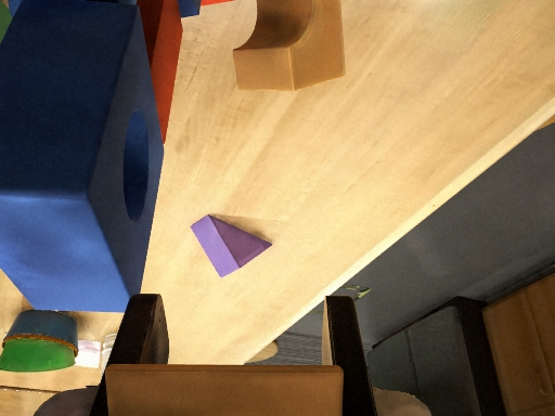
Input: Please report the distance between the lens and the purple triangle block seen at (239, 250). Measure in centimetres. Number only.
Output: 62.8
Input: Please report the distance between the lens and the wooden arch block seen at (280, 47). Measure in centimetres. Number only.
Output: 22.3
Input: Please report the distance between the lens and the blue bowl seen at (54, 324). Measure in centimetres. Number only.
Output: 83.8
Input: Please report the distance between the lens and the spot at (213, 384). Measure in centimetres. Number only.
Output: 8.0
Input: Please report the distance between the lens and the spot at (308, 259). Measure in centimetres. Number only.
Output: 71.2
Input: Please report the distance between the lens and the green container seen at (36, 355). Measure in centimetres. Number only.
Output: 80.1
